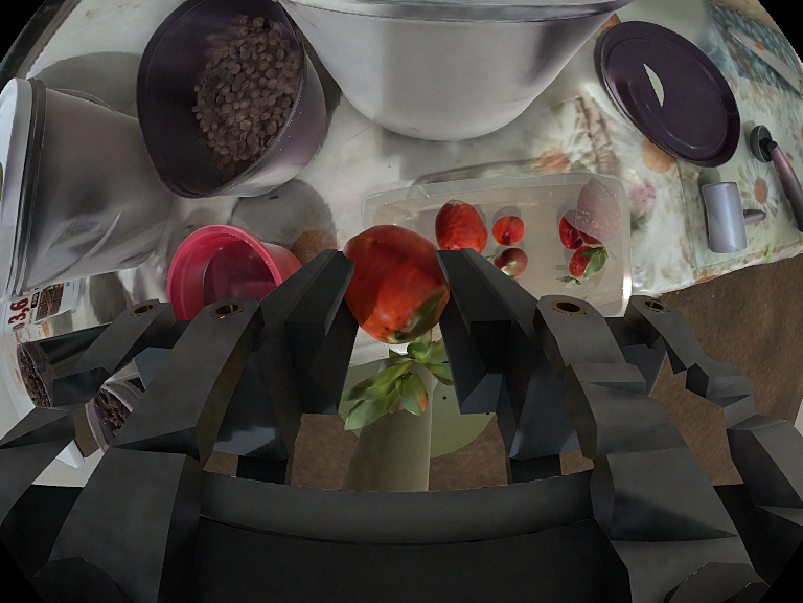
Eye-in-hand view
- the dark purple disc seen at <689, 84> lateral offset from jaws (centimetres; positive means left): -27.8
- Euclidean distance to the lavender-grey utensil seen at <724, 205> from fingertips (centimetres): 28.7
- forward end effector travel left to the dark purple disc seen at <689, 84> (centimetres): 13.0
